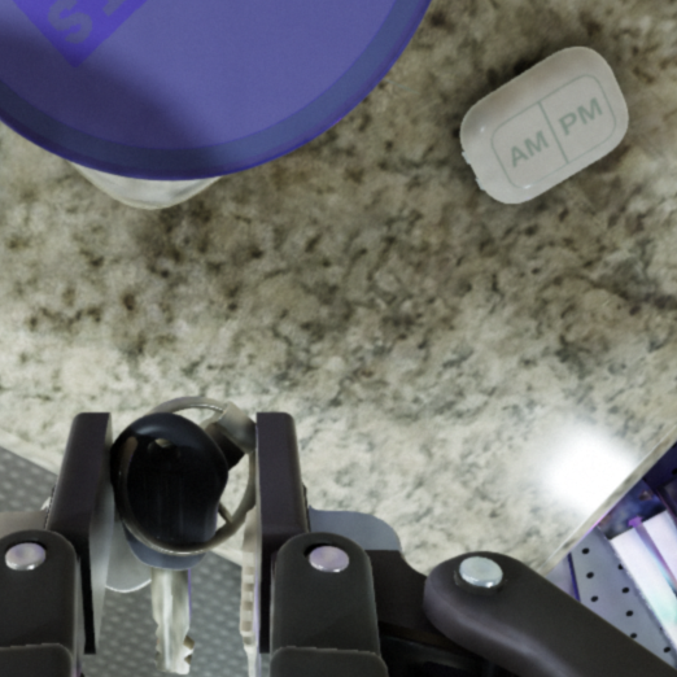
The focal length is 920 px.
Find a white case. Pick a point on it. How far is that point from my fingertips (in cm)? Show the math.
Where the fingertips would meet: pixel (186, 463), depth ≈ 16.1 cm
White case: pixel (549, 140), depth ≈ 35.1 cm
Forward = object depth − fingertip depth = 35.1 − 16.1 = 19.0 cm
Right of the fingertips ≈ 13.3 cm
Down from the fingertips ≈ -10.3 cm
Straight-line distance = √(forward² + right² + down²) = √(19.0² + 13.3² + (-10.3)²) = 25.4 cm
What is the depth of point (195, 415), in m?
0.421
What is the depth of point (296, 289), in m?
0.397
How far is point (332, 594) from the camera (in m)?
0.107
